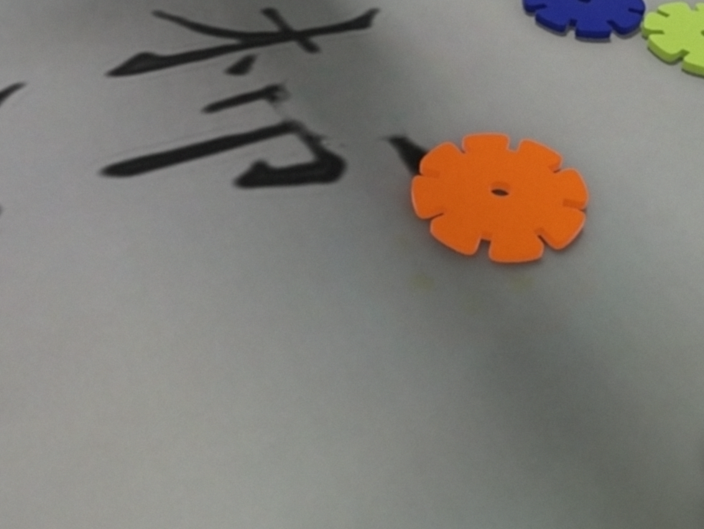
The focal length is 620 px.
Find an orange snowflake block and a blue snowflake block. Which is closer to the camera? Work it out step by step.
Orange snowflake block: at (453, 188), depth ≈ 11.6 cm
Blue snowflake block: at (557, 8), depth ≈ 16.2 cm
Depths: 11.6 < 16.2
Answer: orange snowflake block
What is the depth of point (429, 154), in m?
0.121
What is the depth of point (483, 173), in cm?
11.9
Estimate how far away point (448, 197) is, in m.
0.114
